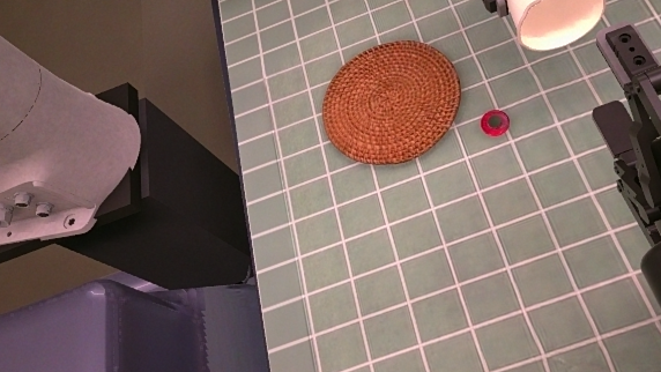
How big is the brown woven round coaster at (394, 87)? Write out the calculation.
Actual span: about 15.3 cm
Opposite edges: (323, 102), (459, 102)
Span in the image = 459 - 323 = 136 px
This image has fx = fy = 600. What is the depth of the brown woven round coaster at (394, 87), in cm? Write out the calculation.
Distance = focal length * actual span / span in the image = 600 * 15.3 / 136 = 67.5 cm
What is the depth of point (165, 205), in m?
0.712
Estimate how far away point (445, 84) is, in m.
0.647
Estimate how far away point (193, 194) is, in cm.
79.1
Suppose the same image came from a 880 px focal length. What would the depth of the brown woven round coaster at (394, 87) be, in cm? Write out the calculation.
Distance = focal length * actual span / span in the image = 880 * 15.3 / 136 = 99.0 cm
